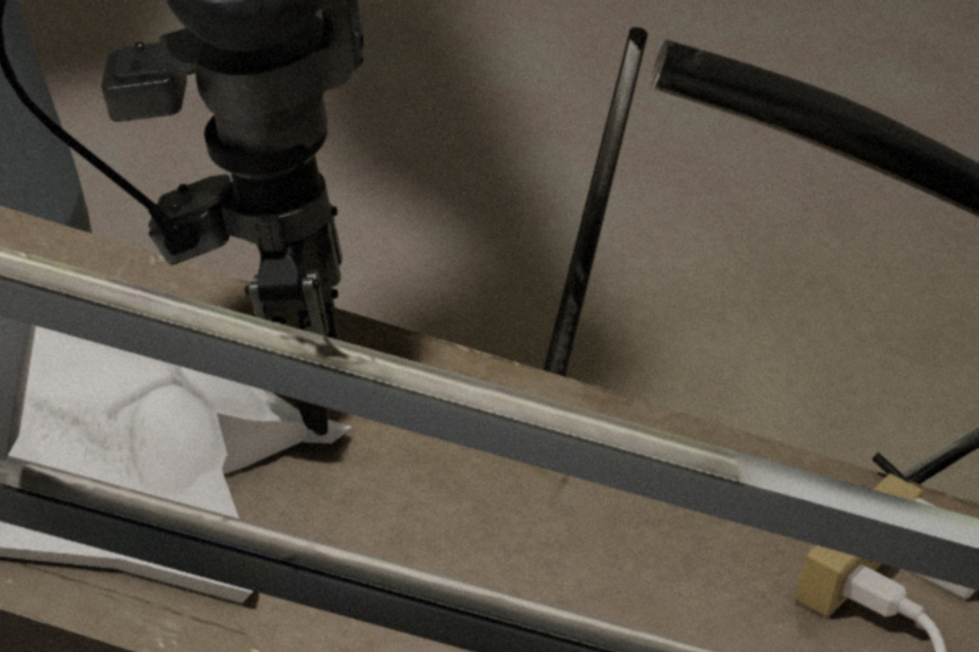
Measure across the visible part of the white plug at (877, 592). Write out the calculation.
Physical size ≈ 4.6 cm
Edges: (847, 577), (919, 614)
Size in the image = sqrt((919 - 847)^2 + (614 - 577)^2) = 81 px
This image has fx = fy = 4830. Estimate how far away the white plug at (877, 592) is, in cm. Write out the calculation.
Distance = focal length * physical size / size in the image = 4830 * 4.6 / 81 = 274.3 cm
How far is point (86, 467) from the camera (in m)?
2.727
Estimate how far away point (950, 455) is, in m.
3.098
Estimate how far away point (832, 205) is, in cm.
419.5
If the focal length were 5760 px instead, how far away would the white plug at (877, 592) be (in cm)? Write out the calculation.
Distance = focal length * physical size / size in the image = 5760 * 4.6 / 81 = 327.1 cm
